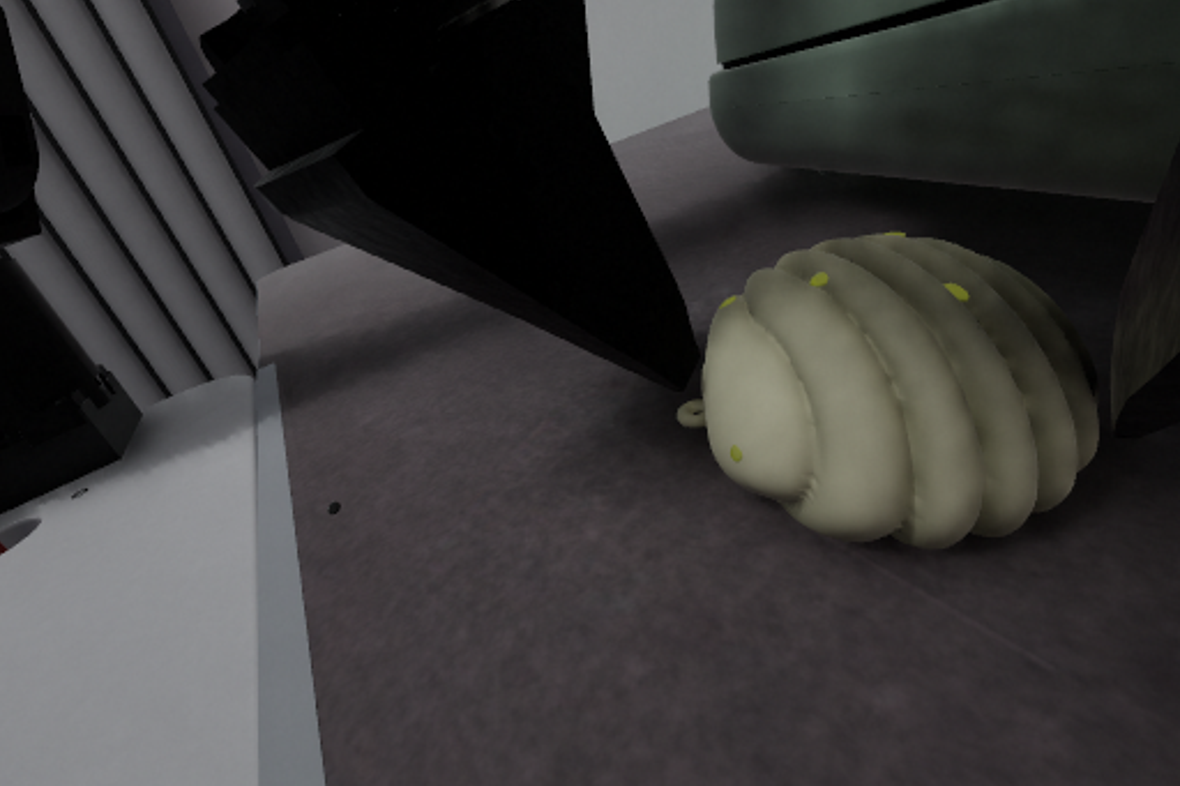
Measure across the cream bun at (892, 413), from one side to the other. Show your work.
Real size ≈ 4.6 cm
Opposite edges: (844, 541), (958, 244)
Apparent size = √((958 - 844)² + (541 - 244)²) = 318 px
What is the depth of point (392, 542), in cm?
10.7
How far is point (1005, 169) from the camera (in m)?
0.124
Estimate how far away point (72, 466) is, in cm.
19.1
